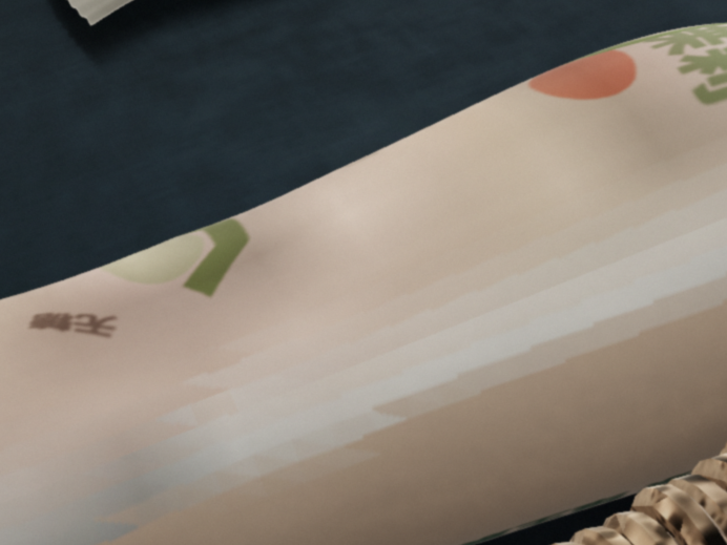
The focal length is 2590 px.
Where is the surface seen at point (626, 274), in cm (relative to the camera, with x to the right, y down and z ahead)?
(3.6, 0.0, 35.2)

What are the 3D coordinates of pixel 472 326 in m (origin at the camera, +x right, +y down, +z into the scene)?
(0.015, 0.007, 0.348)

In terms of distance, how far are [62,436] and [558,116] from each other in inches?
3.30

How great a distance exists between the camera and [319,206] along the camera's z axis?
0.359 metres

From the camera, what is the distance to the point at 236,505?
34.1cm

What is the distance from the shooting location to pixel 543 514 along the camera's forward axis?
367 mm

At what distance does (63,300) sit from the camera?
35.0cm

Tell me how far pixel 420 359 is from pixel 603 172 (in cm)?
3.7

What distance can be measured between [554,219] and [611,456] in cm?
3.5

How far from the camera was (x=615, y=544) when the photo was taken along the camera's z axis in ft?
1.071

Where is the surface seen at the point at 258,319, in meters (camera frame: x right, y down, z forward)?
(-0.014, 0.006, 0.345)

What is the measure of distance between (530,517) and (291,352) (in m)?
0.046

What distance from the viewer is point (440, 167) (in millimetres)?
360

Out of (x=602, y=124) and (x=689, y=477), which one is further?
(x=602, y=124)

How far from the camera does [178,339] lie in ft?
1.127

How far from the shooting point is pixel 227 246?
1.169ft

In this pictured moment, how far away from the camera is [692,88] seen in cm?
36.4

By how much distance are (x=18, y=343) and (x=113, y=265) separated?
0.88 inches

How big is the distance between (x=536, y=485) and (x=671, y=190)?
0.045 meters
